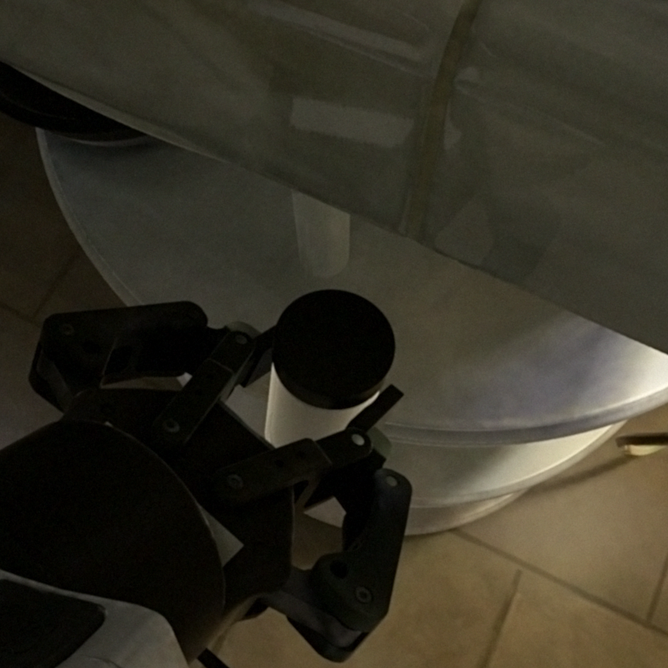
In this image, the depth of point (x=320, y=321) is roughly 0.27 metres.
Depth-wise, of point (x=474, y=126) and point (x=637, y=490), the nearer is point (x=474, y=126).
For point (x=599, y=526) versus point (x=456, y=21), the deeper object is point (x=599, y=526).
